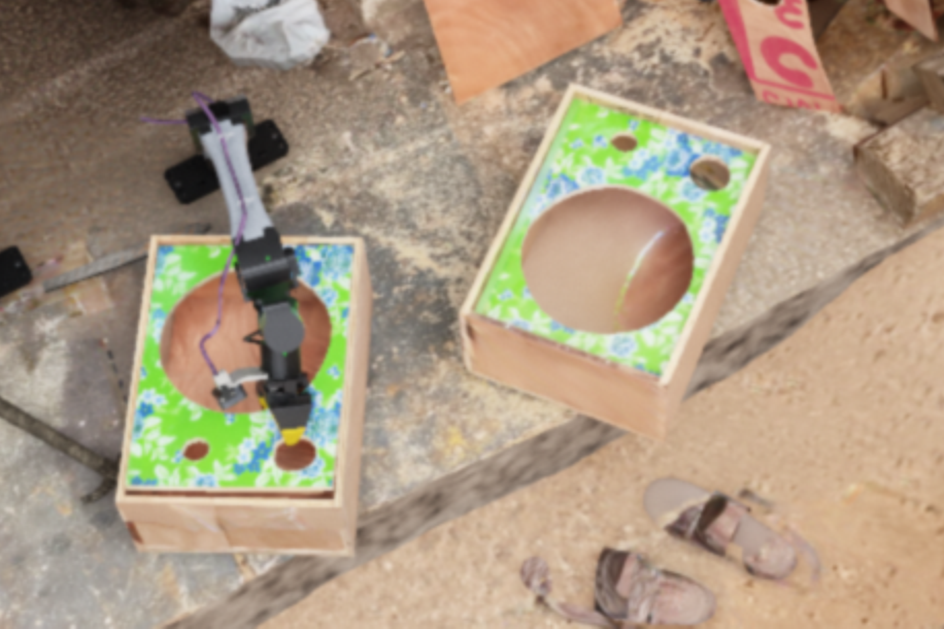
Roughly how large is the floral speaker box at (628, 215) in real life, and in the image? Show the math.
True size ≈ 47.1 cm
Opposite edges: (551, 401), (672, 113)
Apparent size = √((672 - 551)² + (401 - 113)²) = 312 px
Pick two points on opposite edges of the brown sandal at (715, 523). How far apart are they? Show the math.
True size ≈ 25.6 cm
Opposite edges: (645, 490), (797, 561)
Apparent size = √((797 - 645)² + (561 - 490)²) = 168 px
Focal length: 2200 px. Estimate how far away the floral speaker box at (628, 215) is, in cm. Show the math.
Depth = focal length · true size / apparent size = 2200 · 47.1 / 312 = 332.1 cm
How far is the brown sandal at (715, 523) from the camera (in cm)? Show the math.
Depth = focal length · true size / apparent size = 2200 · 25.6 / 168 = 335.2 cm
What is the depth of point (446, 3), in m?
3.467
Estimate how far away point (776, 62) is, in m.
3.474
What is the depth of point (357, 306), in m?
3.205
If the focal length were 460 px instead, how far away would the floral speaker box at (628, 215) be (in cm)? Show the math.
Depth = focal length · true size / apparent size = 460 · 47.1 / 312 = 69.4 cm
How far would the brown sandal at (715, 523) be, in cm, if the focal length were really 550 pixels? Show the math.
Depth = focal length · true size / apparent size = 550 · 25.6 / 168 = 83.8 cm
